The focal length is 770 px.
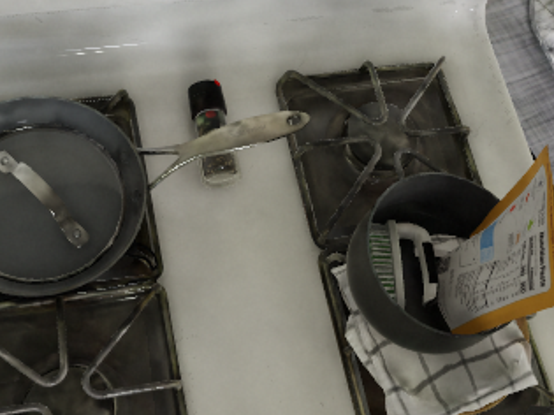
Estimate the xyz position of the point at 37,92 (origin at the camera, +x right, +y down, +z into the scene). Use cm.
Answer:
(-27.0, -13.0, 85.9)

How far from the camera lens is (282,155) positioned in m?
0.89

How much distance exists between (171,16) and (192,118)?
11.8 cm

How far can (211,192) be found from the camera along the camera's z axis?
2.815 feet

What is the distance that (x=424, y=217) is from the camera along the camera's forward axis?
832 mm

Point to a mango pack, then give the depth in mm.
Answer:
(470, 285), 724 mm

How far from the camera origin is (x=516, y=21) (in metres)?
1.23

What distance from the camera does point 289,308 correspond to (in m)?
0.82

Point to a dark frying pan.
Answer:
(231, 134)

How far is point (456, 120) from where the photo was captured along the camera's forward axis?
949mm

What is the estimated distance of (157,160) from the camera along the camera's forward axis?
2.816ft

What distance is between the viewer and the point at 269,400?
78.7 cm

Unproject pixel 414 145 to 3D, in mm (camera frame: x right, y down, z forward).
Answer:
(162, -75, 920)
